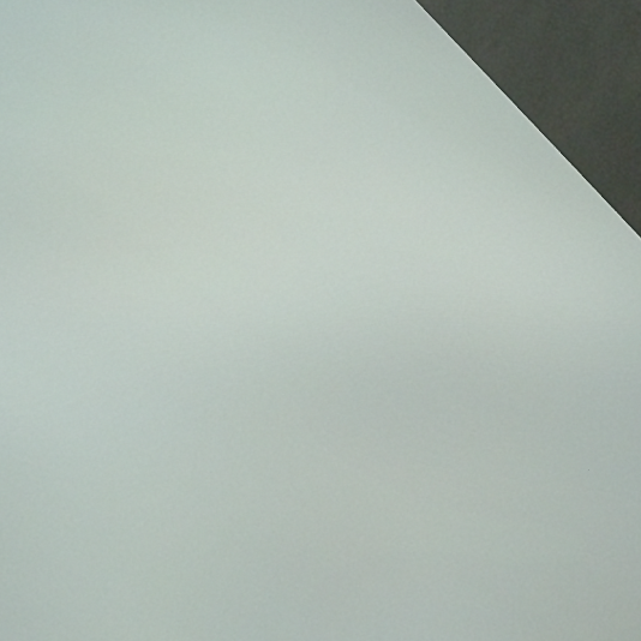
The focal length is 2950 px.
Along the camera's viewing axis, point (223, 190) is 68 cm out.
Of point (107, 461) and point (545, 225), the one in front from the camera's view is point (107, 461).
Going straight from point (171, 425) to point (223, 190) covers 12 cm.
The distance from the camera to point (41, 258) is 64 cm.
Point (41, 258) and point (100, 401) sit about 7 cm from each other.
